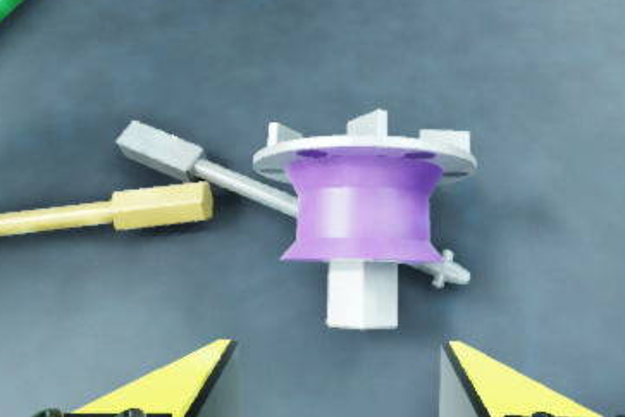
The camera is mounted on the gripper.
### Which way, and how far, should the hand shift sideways to be centered on the pulley? (Unit: cm) Digits only. Use signs: + is right.
1.0

### Estimate the sideways and vertical offset of the grey rod at (148, 147) from the gripper's line of sight. (Unit: cm) Digits only. Count right and up as positive.
[-7.6, 4.7]

### Does reaching the surface at (269, 0) mean moving the hand left or right?
left

### Teleop check — nudging the hand 2 cm forward, would it still be short of the pulley? (Y/N)
Y.

### What forward distance along the tool axis separates the fingertips from the grey rod at (148, 147)? (Unit: cm) Digits only.
8.9

### How far must you still advance to be level with the surface at (269, 0)? (Unit: cm) Digits only.
15.9

### Looking at the wrist feed, should the fingers be moved up or down to point at the pulley?
up

